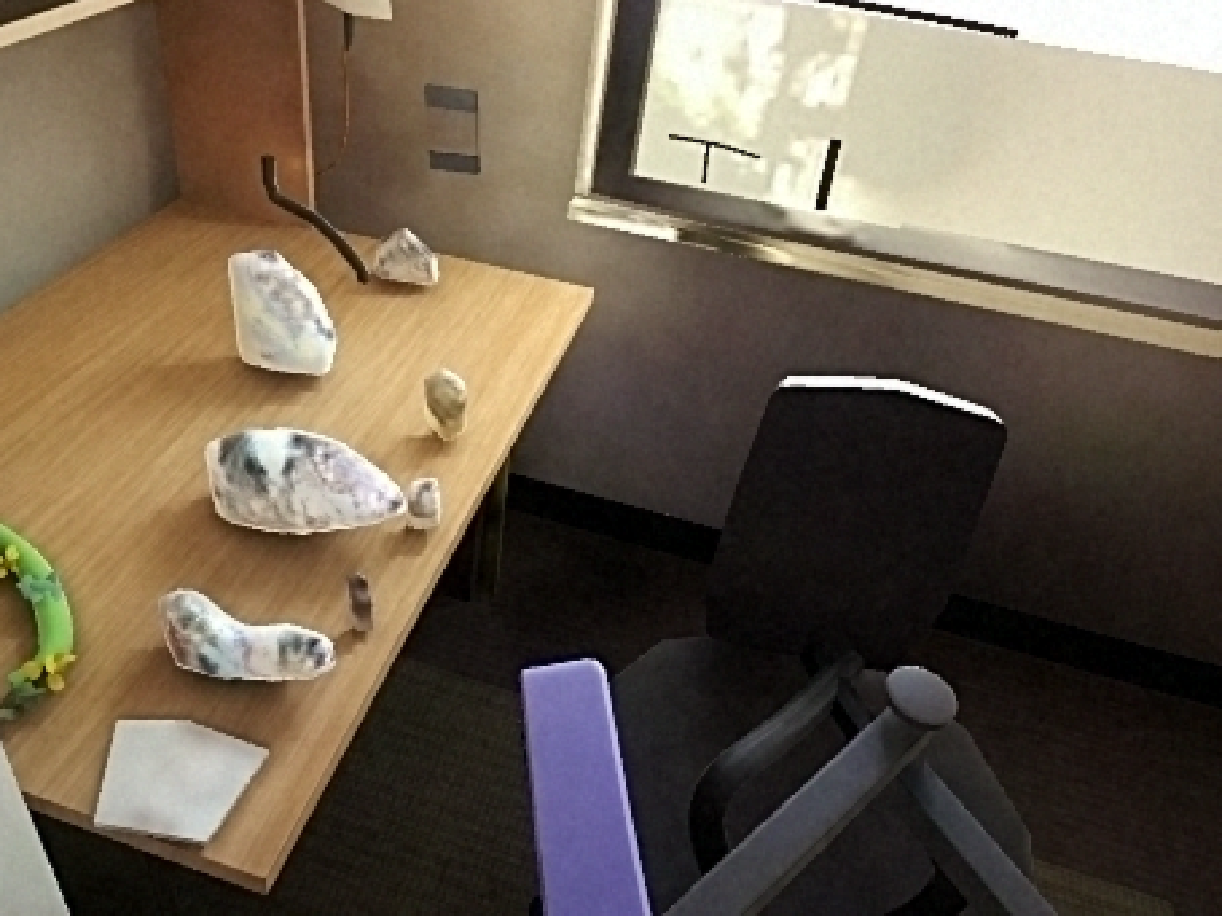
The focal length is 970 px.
Edge to edge, how wide is the flat white slab near (197, 772)?
a: 12.5 cm
b: 18.2 cm
Answer: a
Estimate the camera's range to the green wreath.
a: 92.8 cm
b: 56.1 cm
Answer: a
What is the depth value of the flat white slab near (197, 772)?
a: 24.4 cm
b: 46.1 cm
c: 164.6 cm
d: 87.1 cm
Answer: d
Quick check: how far is the flat white slab near (197, 772) from the green wreath near (52, 656)?
a: 9.3 cm
b: 39.1 cm
c: 19.1 cm
Answer: c
